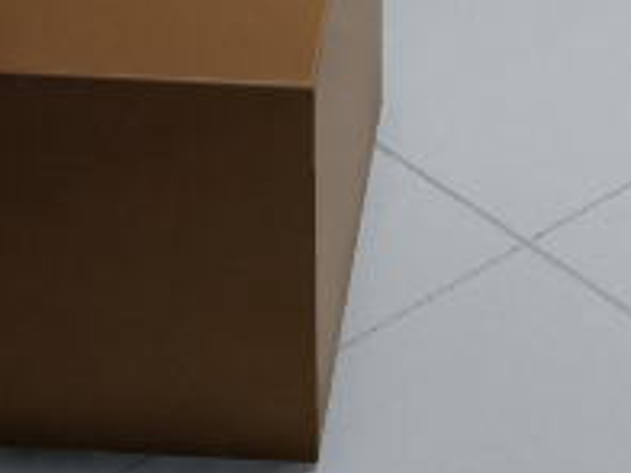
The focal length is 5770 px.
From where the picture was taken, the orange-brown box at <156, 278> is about 5.9 feet away.
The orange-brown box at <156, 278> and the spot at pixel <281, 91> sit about 0.3 feet from each other.
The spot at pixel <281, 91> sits 5.7 feet from the camera.
